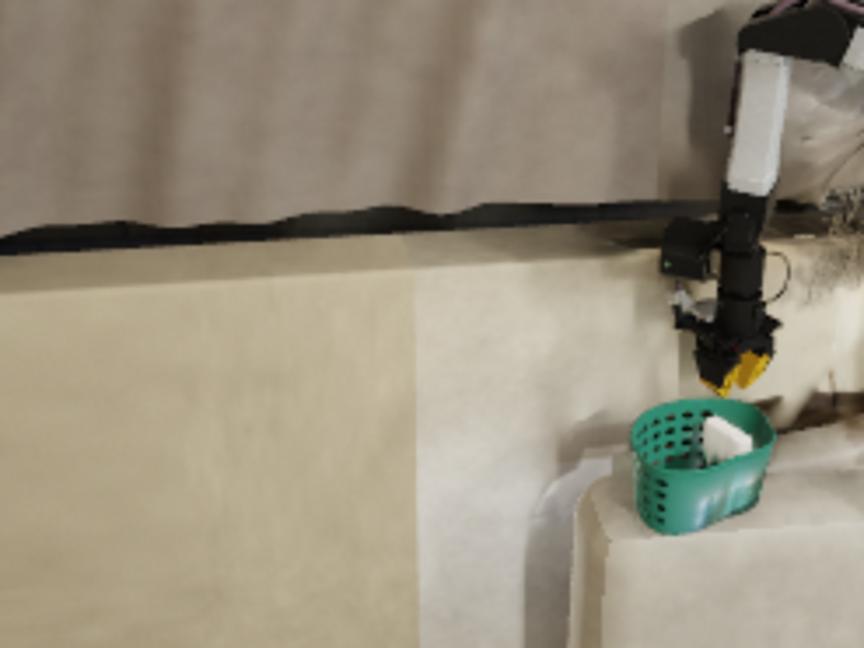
Input: Estimate how far from the lens the green plastic basket at [694, 485] is. Write numbers in words.
Output: Seven feet.
